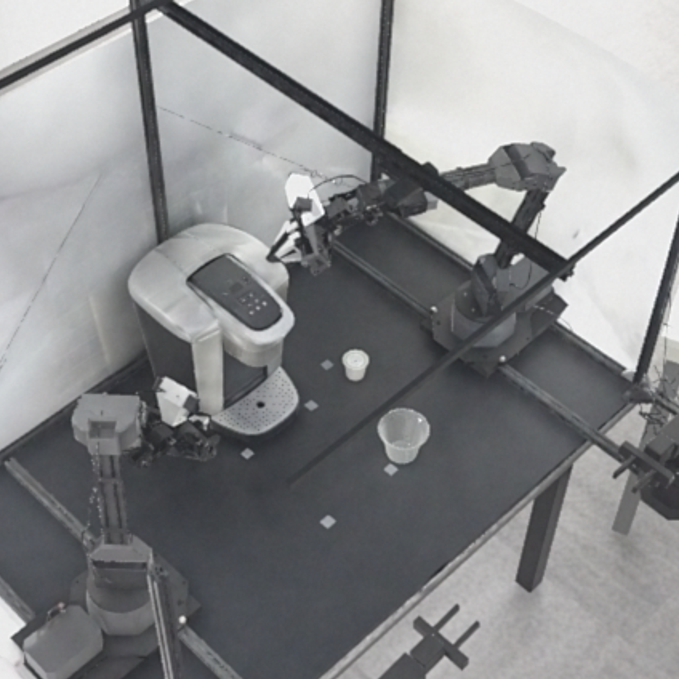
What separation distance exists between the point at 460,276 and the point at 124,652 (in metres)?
1.116

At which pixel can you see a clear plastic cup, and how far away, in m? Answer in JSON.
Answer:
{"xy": [396, 426], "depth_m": 2.501}

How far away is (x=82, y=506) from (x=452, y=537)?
684 mm

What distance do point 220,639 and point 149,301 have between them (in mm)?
607

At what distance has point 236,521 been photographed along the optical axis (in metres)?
2.396

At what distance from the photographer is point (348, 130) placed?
1.828 metres

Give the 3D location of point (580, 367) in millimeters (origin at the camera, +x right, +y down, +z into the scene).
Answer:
(492, 57, 2658)

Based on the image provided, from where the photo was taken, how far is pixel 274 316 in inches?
91.38

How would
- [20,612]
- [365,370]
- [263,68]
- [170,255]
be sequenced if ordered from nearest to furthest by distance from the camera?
[263,68]
[20,612]
[170,255]
[365,370]

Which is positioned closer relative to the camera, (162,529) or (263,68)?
(263,68)

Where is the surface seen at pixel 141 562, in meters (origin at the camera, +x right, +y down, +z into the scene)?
(-0.324, 0.366, 2.134)

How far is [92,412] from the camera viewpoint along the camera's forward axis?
6.443ft

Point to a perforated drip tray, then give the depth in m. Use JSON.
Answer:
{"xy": [271, 405], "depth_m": 2.535}

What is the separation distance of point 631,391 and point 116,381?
1028 mm

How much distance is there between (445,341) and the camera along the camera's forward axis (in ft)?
8.673

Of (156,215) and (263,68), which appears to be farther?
(156,215)

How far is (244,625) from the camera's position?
7.397 feet

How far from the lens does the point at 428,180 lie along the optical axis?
1.754 meters

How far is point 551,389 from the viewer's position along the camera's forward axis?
2.618 m
